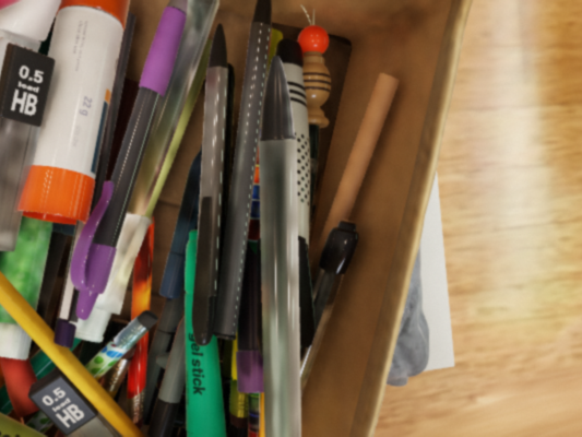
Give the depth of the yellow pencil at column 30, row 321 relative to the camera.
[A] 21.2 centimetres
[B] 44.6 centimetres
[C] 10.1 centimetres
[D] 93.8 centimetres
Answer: A
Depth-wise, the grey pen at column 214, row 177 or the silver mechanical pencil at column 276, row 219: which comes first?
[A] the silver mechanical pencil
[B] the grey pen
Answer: A
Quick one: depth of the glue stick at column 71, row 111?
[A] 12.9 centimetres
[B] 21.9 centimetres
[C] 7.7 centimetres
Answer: B
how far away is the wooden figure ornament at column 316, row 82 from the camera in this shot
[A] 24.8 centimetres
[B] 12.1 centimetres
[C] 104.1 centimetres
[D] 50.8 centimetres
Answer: A
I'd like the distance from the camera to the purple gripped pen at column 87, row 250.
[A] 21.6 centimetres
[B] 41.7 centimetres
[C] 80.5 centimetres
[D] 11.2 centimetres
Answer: A
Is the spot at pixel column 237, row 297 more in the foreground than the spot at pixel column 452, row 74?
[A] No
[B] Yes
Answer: A
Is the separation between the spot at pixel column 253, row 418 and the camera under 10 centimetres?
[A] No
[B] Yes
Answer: A
